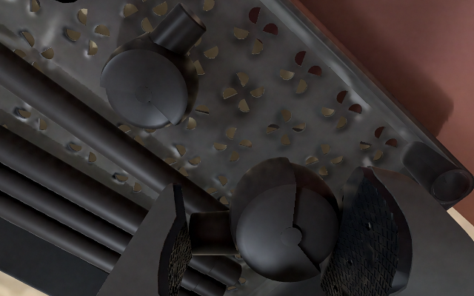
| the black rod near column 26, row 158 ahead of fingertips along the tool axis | 0.029 m |
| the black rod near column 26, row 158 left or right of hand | left |
